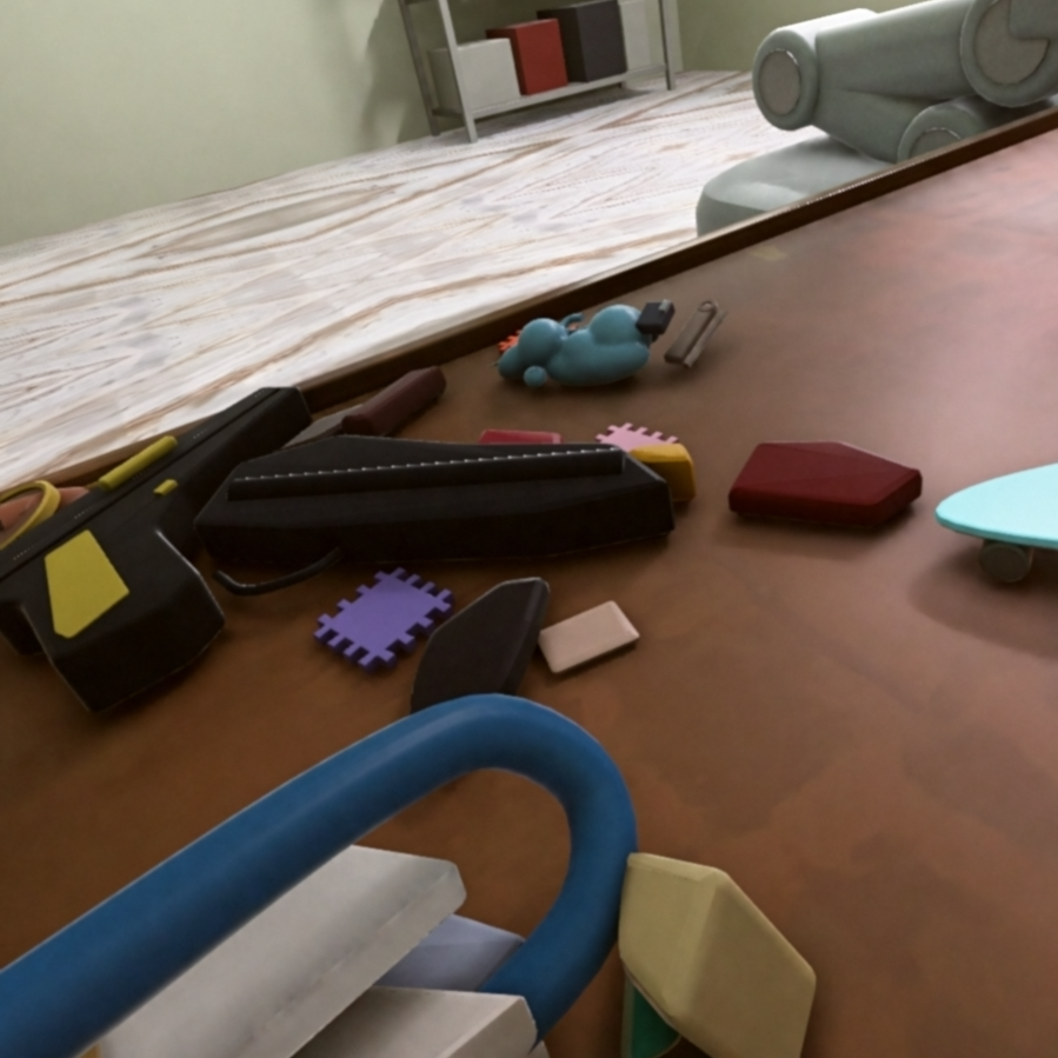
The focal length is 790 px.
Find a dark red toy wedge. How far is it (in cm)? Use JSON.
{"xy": [872, 480], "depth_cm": 30.5}
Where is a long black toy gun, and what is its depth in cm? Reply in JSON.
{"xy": [387, 506], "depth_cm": 32.5}
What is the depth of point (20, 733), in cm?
28.3
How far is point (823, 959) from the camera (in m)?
0.182
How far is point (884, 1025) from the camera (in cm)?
16.9
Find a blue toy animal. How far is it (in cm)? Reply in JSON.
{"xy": [598, 360], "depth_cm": 42.6}
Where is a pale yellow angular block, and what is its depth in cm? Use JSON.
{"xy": [694, 963], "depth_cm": 13.3}
